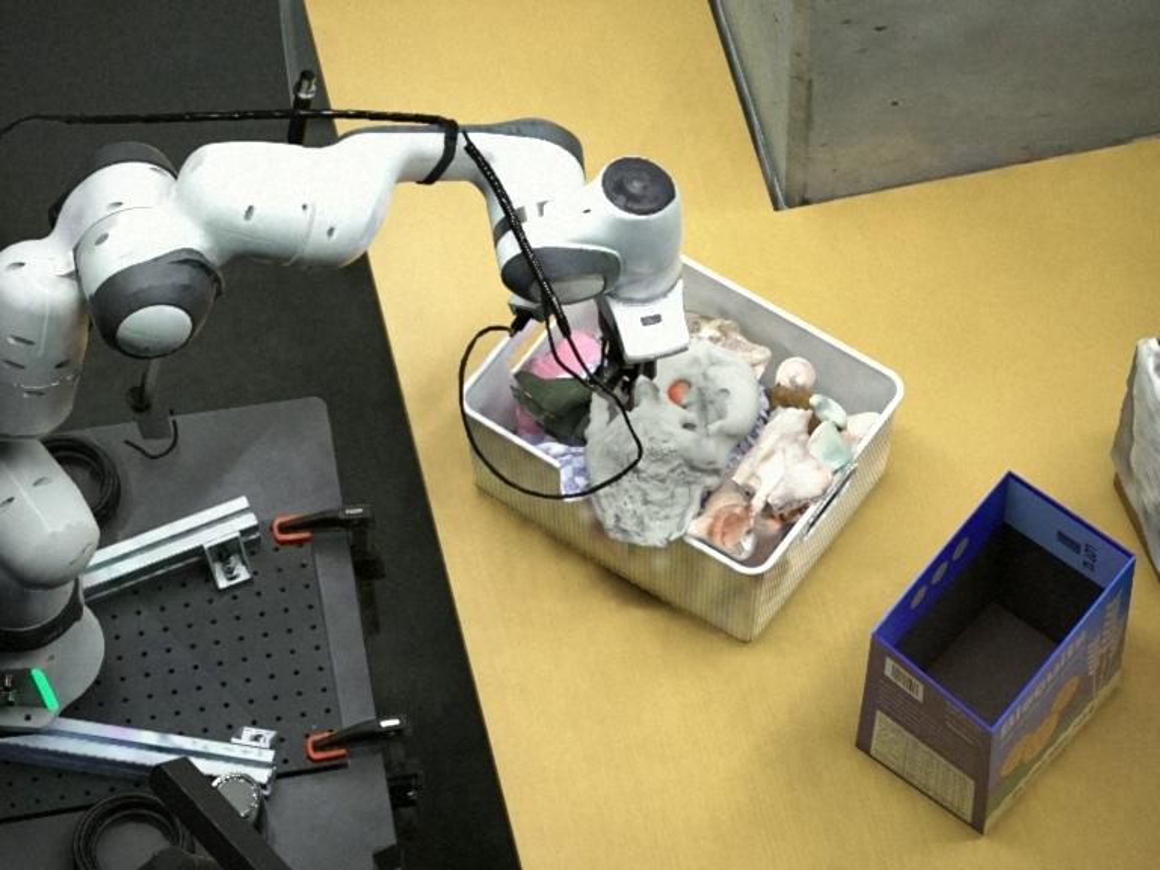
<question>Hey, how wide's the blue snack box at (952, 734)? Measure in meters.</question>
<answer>About 0.3m.</answer>
